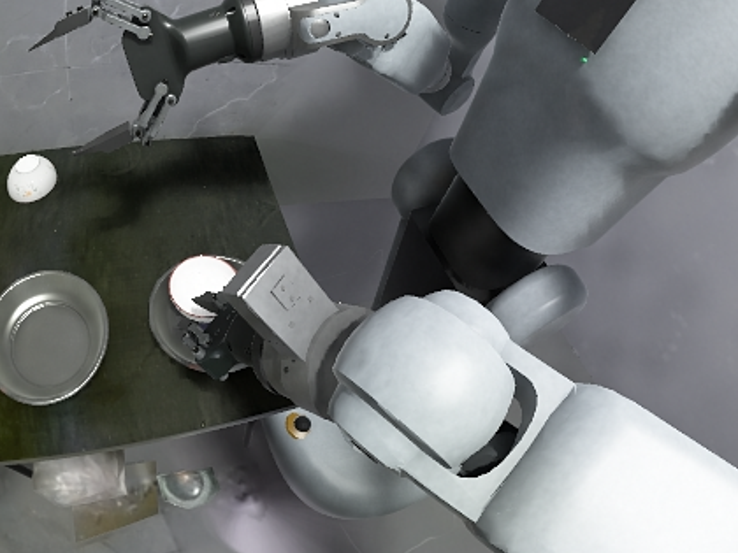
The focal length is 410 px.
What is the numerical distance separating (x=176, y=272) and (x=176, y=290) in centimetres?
2.1

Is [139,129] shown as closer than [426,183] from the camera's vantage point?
Yes

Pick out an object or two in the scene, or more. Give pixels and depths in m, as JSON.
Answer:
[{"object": "white bowl", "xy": [27, 178], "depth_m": 0.442}, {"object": "large steel plate", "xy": [30, 337], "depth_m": 0.366}]

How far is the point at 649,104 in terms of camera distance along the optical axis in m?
0.218

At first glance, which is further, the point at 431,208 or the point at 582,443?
the point at 431,208

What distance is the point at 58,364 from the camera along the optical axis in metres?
0.366

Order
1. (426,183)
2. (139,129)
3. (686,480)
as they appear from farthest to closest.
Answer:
(426,183), (139,129), (686,480)

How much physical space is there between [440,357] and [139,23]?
1.042ft

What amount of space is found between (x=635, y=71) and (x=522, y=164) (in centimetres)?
13.1

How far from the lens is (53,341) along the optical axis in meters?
0.377

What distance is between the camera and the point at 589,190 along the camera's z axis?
11.65 inches

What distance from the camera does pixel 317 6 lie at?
0.274 metres

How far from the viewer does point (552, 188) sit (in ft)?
1.023

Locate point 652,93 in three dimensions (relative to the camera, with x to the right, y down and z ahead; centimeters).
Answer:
(19.3, -12.2, 21.2)

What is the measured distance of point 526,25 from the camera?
27.3 cm

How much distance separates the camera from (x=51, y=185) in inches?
18.95

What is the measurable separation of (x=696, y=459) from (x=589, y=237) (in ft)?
0.939

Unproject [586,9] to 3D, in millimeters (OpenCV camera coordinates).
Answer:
(155, -192, 222)
